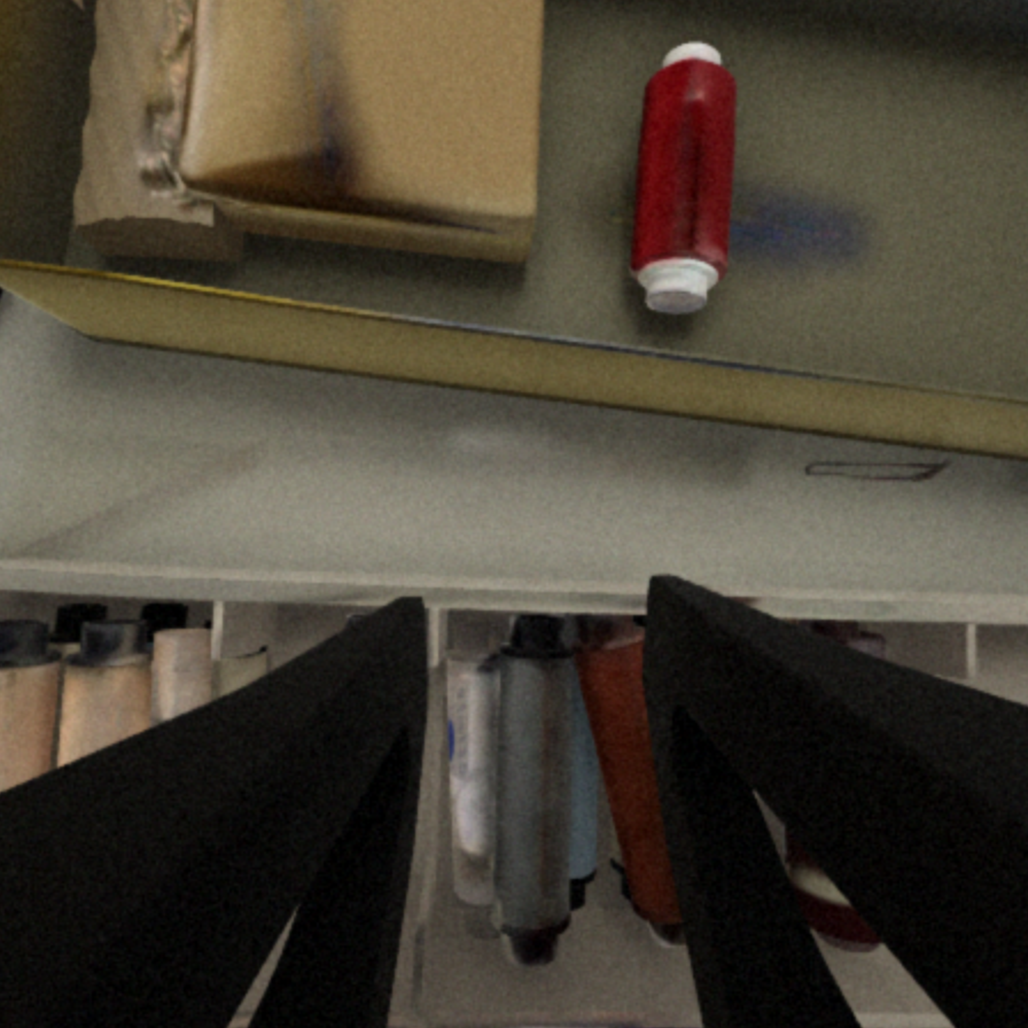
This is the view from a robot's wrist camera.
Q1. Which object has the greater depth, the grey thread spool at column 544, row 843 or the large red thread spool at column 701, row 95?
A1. large red thread spool

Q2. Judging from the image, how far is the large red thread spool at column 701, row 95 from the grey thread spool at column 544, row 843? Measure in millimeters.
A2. 153

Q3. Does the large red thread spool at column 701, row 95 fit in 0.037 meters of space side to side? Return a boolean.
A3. true

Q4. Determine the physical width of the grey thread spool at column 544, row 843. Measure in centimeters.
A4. 1.4

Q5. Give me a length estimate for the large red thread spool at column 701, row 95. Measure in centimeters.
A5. 6.0

